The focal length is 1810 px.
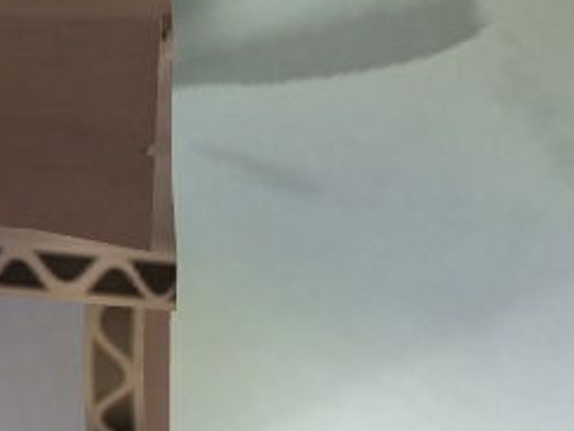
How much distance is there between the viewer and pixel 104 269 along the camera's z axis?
0.104 meters

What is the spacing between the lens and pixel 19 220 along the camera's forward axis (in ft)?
0.348

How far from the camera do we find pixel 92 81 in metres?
0.133

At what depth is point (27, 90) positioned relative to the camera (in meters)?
0.129

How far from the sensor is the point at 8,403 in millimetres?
171

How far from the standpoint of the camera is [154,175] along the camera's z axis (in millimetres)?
116

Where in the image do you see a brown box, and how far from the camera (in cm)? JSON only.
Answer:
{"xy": [12, 74], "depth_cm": 13.3}

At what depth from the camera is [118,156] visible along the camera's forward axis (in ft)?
0.389

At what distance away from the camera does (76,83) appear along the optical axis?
0.132 metres
